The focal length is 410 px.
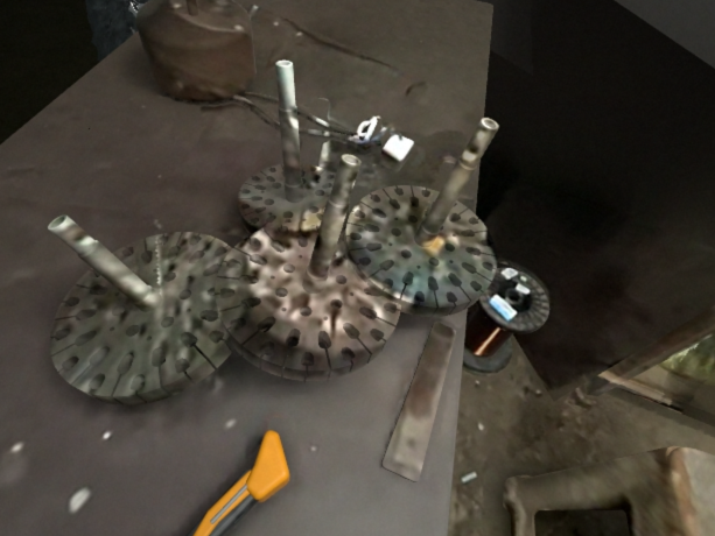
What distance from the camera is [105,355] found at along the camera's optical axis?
0.837 feet

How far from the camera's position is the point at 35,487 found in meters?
0.237

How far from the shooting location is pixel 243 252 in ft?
0.948

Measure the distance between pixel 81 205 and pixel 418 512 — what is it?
1.183 feet

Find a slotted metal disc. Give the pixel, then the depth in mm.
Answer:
(288, 281), 278 mm

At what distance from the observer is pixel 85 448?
0.251 m

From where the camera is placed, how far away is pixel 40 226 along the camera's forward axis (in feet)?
1.115

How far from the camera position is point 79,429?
257mm

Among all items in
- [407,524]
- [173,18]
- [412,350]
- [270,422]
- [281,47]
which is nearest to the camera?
[407,524]

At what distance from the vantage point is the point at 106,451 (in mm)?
251

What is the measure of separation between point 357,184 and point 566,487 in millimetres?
696

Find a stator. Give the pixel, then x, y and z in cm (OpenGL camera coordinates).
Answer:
(434, 256), at (5.8, 0.8, -30.6)

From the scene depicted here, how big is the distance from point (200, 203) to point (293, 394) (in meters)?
0.198

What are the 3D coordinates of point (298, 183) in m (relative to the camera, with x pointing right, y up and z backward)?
(-0.047, 0.067, -0.324)

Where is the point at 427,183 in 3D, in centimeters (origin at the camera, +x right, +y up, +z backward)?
(7.3, 8.7, -42.1)

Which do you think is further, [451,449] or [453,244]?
[453,244]

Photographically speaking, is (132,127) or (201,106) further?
(201,106)

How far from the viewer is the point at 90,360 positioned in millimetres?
247

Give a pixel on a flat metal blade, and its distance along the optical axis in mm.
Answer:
(400,463), 262 mm

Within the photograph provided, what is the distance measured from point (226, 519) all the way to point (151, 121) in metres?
0.384
